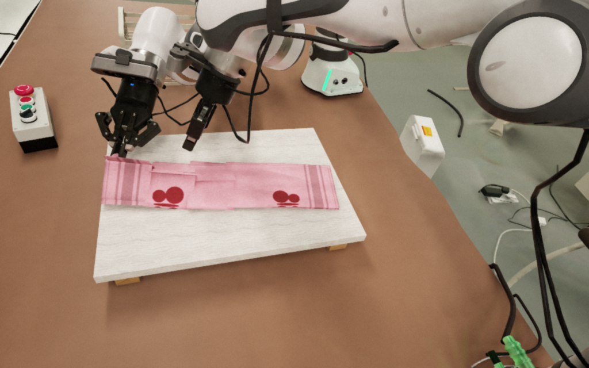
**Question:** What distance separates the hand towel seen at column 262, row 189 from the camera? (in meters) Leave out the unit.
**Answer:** 0.747

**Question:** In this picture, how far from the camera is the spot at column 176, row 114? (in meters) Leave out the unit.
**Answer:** 1.016

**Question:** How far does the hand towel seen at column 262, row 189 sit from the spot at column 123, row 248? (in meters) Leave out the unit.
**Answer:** 0.286

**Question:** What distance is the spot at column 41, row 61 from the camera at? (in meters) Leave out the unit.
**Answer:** 1.090

